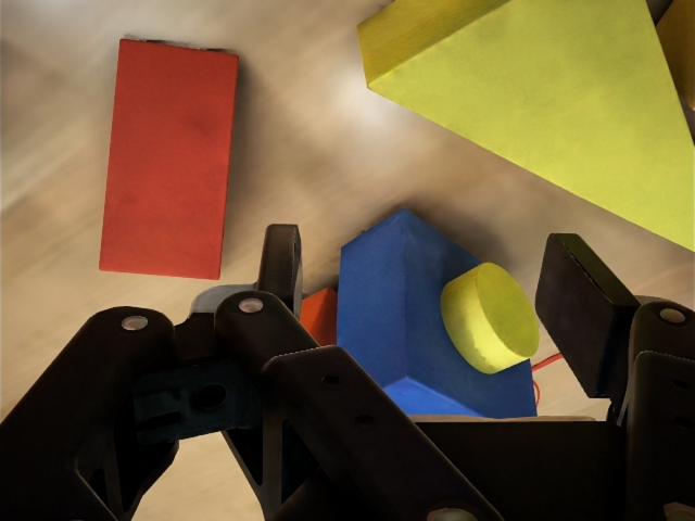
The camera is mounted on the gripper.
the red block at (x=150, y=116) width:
36 millimeters
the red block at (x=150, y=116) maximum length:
72 millimeters
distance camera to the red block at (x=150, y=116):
218 millimeters
